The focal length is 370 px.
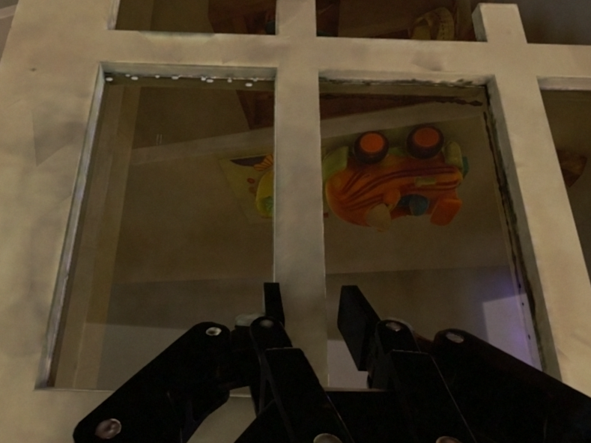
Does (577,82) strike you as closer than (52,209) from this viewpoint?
No

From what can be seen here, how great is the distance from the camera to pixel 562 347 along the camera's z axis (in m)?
0.180

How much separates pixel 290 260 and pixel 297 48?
0.137 m

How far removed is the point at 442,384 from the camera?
0.093m

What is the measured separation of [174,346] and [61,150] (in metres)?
0.147

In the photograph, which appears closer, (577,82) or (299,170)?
(299,170)

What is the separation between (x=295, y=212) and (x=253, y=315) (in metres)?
0.068

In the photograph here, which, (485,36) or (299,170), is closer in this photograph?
(299,170)

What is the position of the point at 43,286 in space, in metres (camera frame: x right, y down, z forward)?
(-0.121, 0.031, 0.158)

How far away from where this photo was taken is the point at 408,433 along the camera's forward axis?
8.3 cm

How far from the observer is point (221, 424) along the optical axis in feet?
0.471

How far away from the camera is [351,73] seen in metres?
0.241

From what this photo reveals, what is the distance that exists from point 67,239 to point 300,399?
15.2 cm

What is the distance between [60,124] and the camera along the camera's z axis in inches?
7.76

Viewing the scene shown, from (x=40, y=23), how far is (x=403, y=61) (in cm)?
22.3

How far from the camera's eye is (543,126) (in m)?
0.236

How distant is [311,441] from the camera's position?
7.0cm

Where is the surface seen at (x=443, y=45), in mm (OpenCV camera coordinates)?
(87, -104, 255)

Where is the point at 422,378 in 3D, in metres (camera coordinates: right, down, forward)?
(0.032, 0.041, 0.095)

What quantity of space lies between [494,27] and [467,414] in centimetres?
24.2

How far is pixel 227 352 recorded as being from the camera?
114 mm
